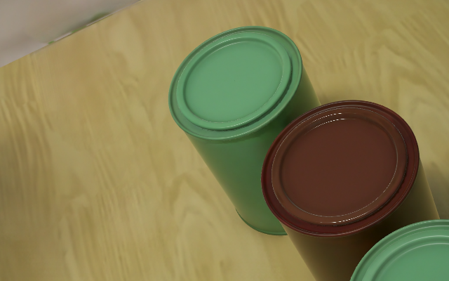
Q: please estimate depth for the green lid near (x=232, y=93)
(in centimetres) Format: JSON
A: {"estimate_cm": 61.3}
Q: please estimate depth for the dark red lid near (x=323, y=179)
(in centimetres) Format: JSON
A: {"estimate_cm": 54.3}
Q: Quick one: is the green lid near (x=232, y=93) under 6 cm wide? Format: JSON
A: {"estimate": false}
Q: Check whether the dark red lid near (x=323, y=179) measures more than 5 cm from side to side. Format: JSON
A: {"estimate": true}
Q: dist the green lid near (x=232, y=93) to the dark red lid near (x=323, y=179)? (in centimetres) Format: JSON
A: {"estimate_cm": 10.8}
